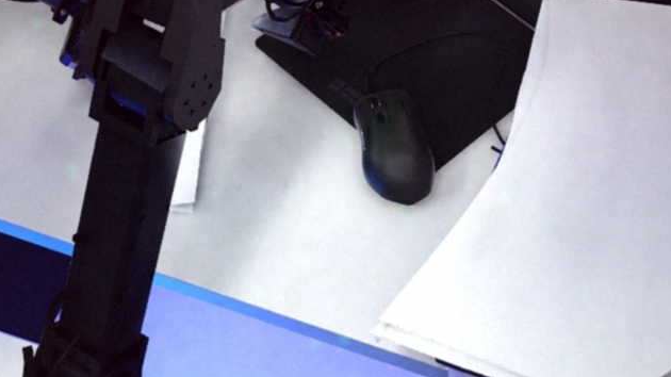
Prompt: Can you measure the mouse seen at (399,128) to the spot at (312,29)?
Response: ~0.13 metres

Prompt: What's the as-the-crow-flies distance from the spot at (556,340) to the spot at (382,249)?
Response: ~0.25 metres

Prompt: Is the mouse seen at (399,128) or is the spot at (556,340) the farther one from the camera?
Response: the mouse seen at (399,128)

Prompt: I want to know how far the spot at (341,11) is from the spot at (441,214).
Response: ~0.21 metres

Prompt: Distance, the spot at (607,91) to the spot at (247,374)?
Response: ~0.99 metres

Prompt: How far is the spot at (312,29) from me, looking through this camera?
Response: ~1.44 metres

